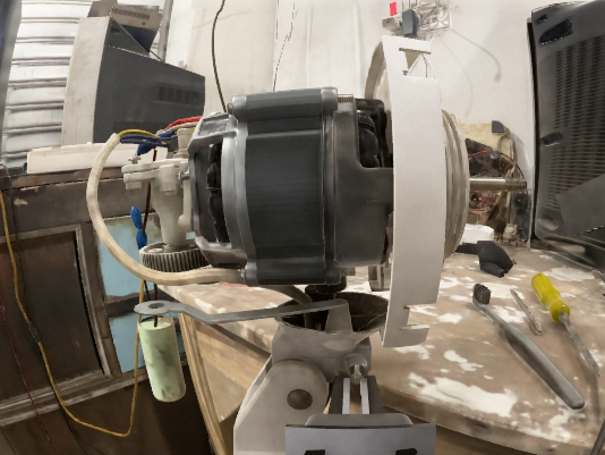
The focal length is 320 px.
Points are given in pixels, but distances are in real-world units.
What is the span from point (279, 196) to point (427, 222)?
54 millimetres

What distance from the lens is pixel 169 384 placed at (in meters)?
0.223

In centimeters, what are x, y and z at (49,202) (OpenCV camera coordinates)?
(-49.0, -5.9, 49.0)

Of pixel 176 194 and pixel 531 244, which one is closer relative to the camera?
pixel 176 194

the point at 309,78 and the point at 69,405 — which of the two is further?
the point at 309,78

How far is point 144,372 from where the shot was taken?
647 millimetres

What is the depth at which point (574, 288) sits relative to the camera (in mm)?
311

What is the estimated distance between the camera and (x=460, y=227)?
0.125 m

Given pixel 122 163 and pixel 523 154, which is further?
pixel 523 154

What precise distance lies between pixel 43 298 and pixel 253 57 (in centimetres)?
121.0

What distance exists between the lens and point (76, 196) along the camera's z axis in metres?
0.530

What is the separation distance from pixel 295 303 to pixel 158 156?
0.583 meters

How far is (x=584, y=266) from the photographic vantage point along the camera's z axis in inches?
15.81

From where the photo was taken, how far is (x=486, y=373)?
7.19 inches

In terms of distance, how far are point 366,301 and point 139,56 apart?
845mm

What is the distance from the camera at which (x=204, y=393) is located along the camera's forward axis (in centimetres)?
47.8

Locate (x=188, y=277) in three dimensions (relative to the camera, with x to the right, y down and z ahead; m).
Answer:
(-0.051, 0.021, 0.136)

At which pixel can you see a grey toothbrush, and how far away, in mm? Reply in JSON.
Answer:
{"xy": [513, 338], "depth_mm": 208}

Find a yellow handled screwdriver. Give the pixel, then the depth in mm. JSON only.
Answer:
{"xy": [544, 292], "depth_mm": 268}
